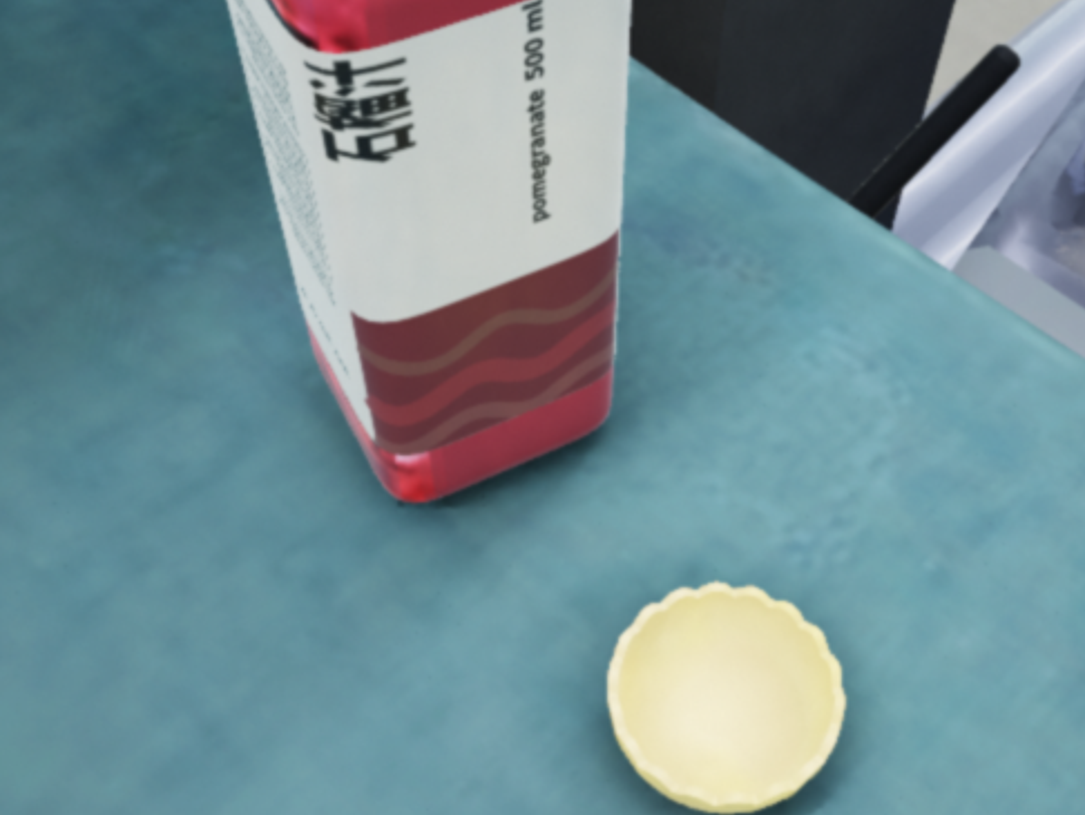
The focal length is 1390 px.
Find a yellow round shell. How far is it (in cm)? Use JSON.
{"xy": [737, 662], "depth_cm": 29.7}
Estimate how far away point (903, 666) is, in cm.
30.1
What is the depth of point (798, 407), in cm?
34.0
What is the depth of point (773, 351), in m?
0.350
